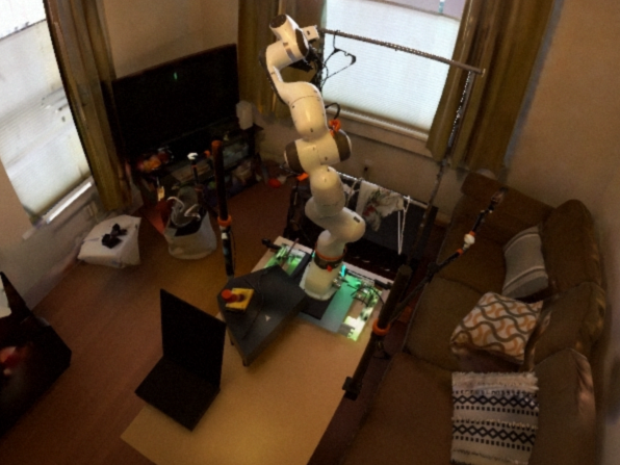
Comparing the curtain seen at (509,24) with the laptop seen at (199,337), the nearer to the camera is the laptop.
From where the picture was taken, pixel (424,301) is about 2.04m away.
The distance from the camera to the white floral cloth seen at (383,205) minus the distance to the patterned pillow seen at (499,320) comes out to 0.36m.
